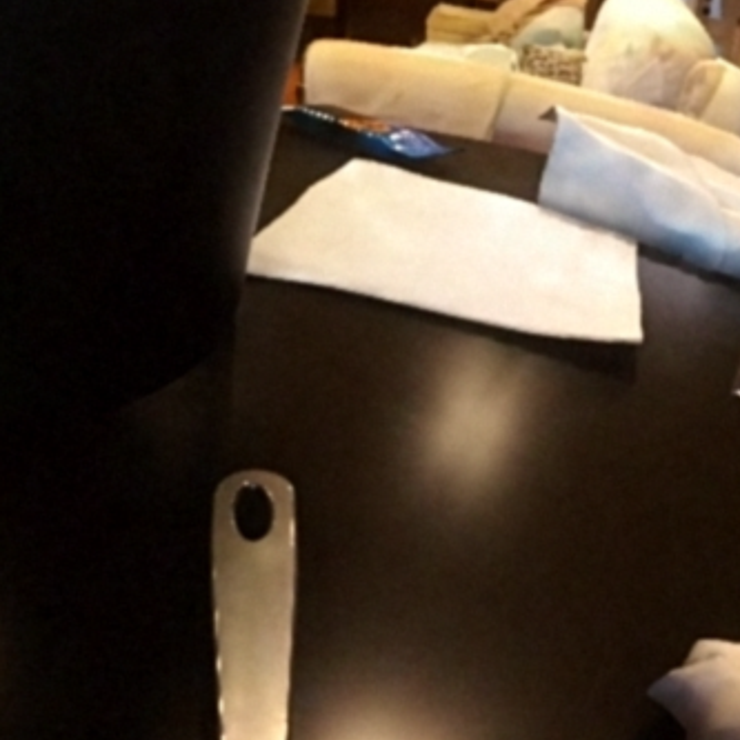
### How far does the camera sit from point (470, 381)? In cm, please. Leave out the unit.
25.0

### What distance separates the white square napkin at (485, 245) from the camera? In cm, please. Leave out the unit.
34.8

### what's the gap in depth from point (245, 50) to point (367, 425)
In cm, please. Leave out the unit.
4.5

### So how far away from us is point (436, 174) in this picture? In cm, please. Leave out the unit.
44.9

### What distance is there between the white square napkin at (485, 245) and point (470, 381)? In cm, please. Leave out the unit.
11.7

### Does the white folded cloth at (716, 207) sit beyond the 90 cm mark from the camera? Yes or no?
No.

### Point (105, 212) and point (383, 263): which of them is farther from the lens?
point (383, 263)

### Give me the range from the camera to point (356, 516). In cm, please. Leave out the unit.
18.8

